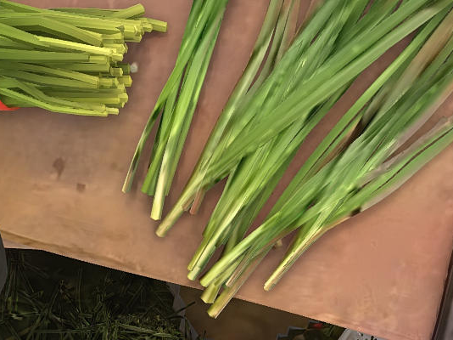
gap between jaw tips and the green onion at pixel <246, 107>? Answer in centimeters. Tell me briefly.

Looks like 25.7 cm.

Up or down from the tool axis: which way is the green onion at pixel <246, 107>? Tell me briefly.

It's down in the gripper's frame.

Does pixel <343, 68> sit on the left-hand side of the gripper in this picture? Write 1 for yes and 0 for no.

0

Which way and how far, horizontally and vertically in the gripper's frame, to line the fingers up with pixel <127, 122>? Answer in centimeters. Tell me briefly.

It's 9.0 cm left and 3.6 cm down.

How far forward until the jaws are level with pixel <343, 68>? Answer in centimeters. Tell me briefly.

About 25.3 cm, forward only.

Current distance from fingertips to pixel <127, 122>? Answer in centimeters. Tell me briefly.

Around 27.7 cm, I'd say.

